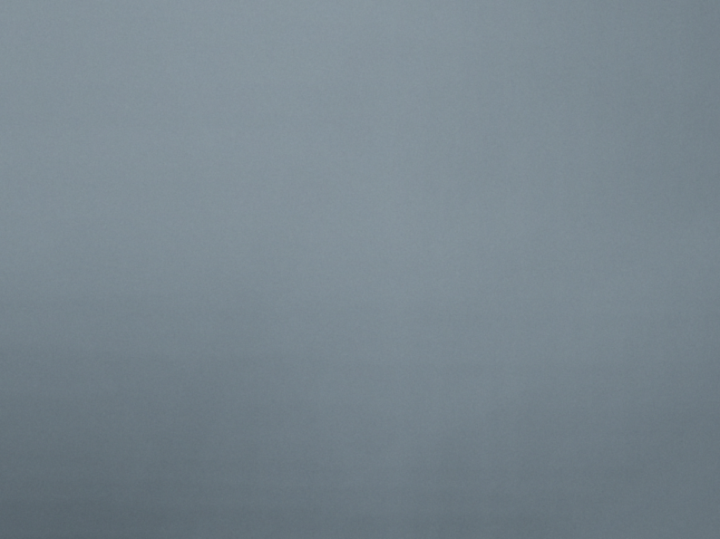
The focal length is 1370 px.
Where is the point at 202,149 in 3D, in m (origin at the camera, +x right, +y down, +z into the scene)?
(-0.006, -0.004, 0.049)

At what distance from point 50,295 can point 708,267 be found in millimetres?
23

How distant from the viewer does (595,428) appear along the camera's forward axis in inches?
1.87

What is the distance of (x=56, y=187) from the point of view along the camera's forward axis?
50 millimetres

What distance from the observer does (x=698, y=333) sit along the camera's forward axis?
0.154 feet

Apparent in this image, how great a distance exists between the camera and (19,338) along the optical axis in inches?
1.96

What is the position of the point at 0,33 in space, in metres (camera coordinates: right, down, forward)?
(-0.013, -0.008, 0.050)

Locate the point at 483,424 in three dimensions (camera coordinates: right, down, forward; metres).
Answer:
(0.004, 0.005, 0.048)

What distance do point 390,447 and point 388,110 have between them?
0.039 feet

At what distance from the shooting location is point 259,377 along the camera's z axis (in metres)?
0.05

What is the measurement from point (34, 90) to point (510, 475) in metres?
0.02

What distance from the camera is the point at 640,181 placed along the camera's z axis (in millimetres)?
47

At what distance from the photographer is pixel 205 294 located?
49mm

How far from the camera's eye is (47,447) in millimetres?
50

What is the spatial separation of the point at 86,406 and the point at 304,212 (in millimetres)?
10

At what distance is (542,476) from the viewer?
4.8cm
